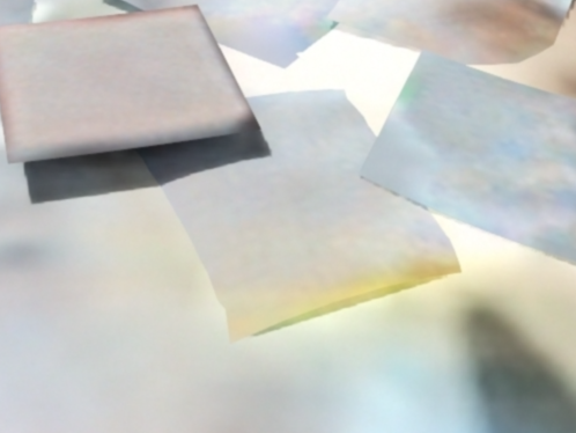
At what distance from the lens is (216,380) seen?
14.9 centimetres

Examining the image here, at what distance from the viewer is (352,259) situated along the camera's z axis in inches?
6.57

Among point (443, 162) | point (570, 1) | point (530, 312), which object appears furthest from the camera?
point (570, 1)

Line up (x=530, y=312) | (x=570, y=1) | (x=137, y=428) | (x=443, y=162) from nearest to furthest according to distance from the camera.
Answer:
(x=137, y=428), (x=530, y=312), (x=443, y=162), (x=570, y=1)

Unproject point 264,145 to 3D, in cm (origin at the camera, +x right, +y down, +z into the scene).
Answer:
(-0.4, -1.3, 18.8)

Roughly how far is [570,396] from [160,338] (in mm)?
61

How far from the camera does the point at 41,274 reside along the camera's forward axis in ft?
0.535

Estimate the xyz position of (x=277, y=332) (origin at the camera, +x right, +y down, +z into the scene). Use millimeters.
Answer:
(-2, 18, 157)

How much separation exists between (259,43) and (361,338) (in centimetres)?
8.3

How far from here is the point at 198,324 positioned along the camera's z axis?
0.157 meters

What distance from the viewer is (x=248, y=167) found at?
183 millimetres

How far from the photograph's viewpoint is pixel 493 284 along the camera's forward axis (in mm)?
167

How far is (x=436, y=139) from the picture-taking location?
192mm

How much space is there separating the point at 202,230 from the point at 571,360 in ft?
0.206

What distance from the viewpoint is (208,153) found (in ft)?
0.609

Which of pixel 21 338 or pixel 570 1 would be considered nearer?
pixel 21 338

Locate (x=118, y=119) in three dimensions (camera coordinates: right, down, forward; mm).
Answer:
(-30, -17, 182)

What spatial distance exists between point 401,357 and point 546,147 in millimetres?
60

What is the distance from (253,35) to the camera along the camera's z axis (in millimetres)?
218

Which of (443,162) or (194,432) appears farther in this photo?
(443,162)

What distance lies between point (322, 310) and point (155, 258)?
2.9cm

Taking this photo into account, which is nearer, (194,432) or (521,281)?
(194,432)
